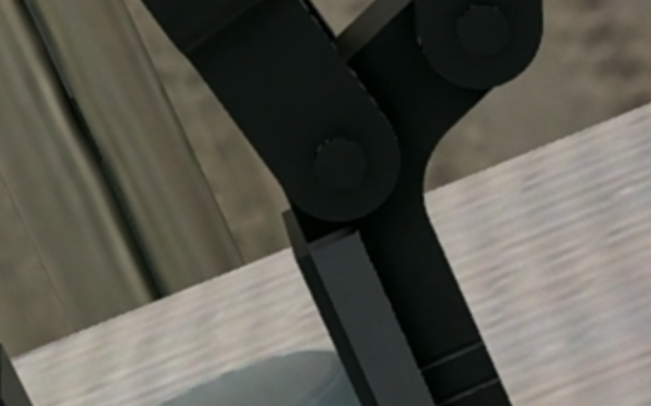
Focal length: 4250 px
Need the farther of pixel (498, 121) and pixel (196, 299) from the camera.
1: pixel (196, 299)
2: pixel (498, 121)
2
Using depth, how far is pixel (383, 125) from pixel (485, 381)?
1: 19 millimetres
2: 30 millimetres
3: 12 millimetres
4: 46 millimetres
2
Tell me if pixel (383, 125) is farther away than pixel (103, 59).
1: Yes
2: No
2
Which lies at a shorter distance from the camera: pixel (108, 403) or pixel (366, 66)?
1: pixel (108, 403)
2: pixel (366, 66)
2
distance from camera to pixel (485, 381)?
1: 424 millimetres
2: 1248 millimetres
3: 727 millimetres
1
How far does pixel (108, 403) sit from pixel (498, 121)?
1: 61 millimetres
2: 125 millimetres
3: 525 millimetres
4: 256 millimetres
4
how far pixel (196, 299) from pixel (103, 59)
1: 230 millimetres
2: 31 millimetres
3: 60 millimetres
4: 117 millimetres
1
